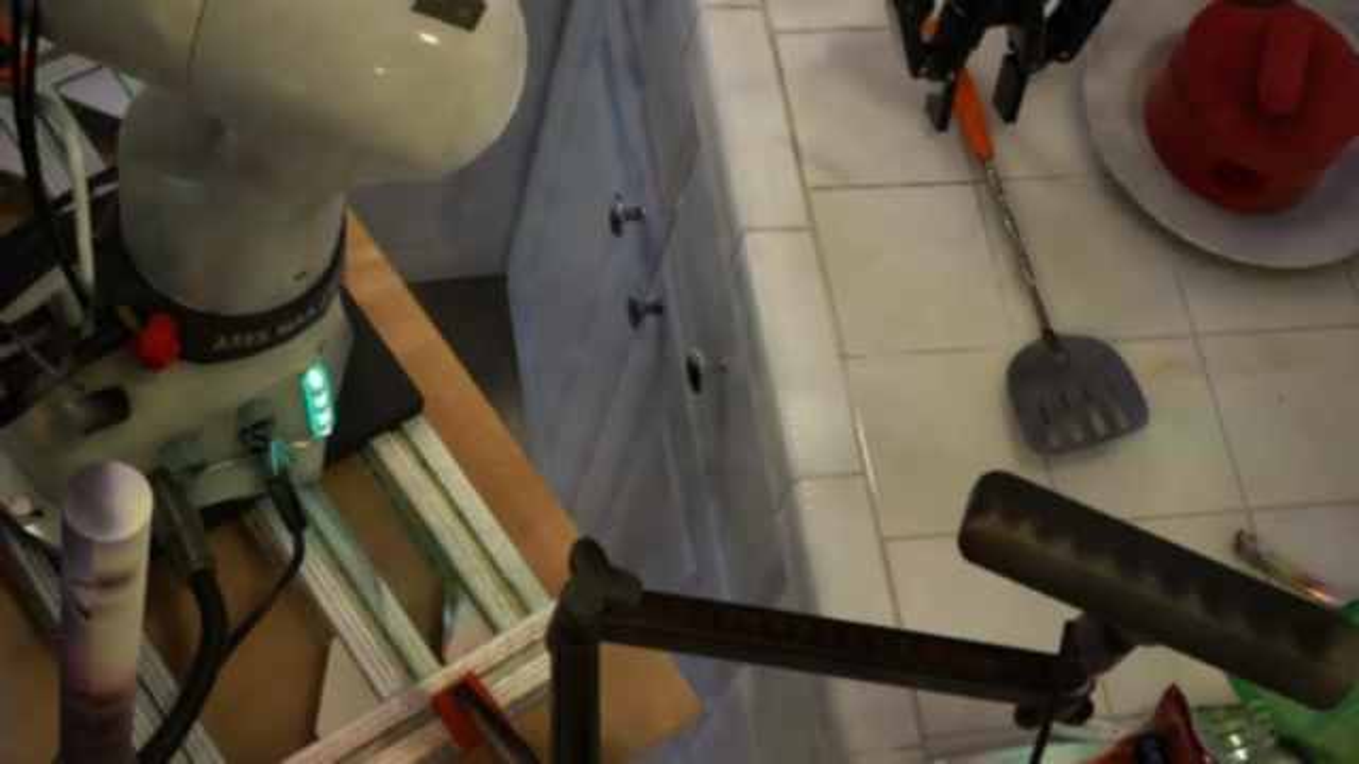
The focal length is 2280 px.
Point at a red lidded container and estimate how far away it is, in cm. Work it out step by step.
Position in the image: (1232, 75)
Endpoints: (1183, 186), (1326, 19)
Apparent size = sqrt((1326 - 1183)**2 + (186 - 19)**2) = 220 px
Physical size ~ 13.4 cm
Depth = focal length * physical size / apparent size = 2280 * 13.4 / 220 = 138.9 cm
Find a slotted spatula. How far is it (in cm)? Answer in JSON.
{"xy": [1035, 368], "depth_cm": 128.8}
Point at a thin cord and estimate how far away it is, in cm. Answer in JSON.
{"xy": [300, 533], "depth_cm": 121.4}
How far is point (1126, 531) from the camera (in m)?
0.95
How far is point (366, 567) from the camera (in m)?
1.26
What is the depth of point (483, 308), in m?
2.30
